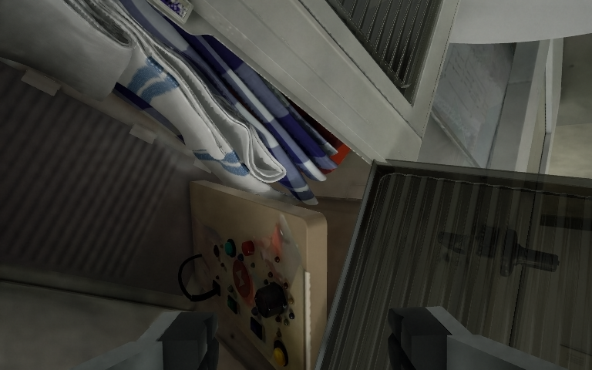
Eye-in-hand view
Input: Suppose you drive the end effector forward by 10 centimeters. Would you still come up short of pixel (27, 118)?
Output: yep
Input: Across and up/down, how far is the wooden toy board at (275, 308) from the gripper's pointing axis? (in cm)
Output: left: 1.8 centimeters, down: 5.9 centimeters
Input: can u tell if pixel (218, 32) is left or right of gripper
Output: left
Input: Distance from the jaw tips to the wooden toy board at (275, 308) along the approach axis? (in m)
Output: 0.138 meters
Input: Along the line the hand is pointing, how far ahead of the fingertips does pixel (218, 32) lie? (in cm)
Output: 7.7 centimeters
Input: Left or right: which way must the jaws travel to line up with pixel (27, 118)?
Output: left
